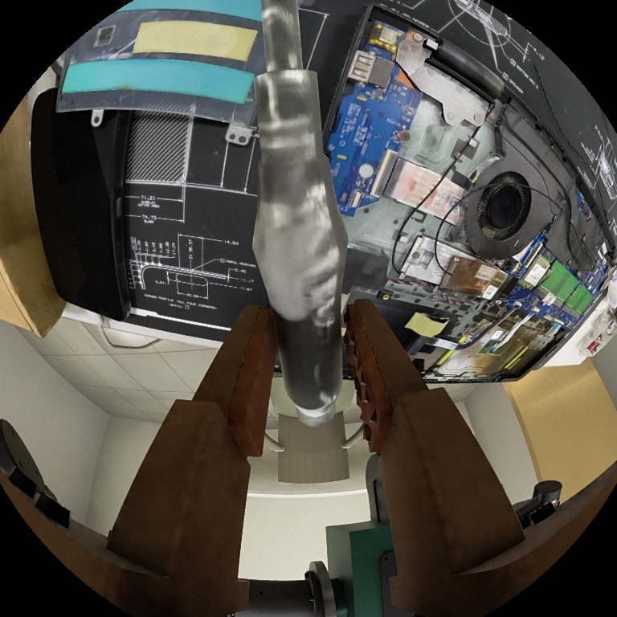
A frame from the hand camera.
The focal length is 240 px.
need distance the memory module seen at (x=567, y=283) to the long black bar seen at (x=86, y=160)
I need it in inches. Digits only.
13.7

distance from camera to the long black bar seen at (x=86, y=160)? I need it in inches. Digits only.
2.7

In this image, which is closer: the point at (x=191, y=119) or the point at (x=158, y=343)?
point at (x=191, y=119)

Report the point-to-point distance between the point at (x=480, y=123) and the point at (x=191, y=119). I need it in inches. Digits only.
5.0

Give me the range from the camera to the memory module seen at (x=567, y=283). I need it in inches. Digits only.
5.0

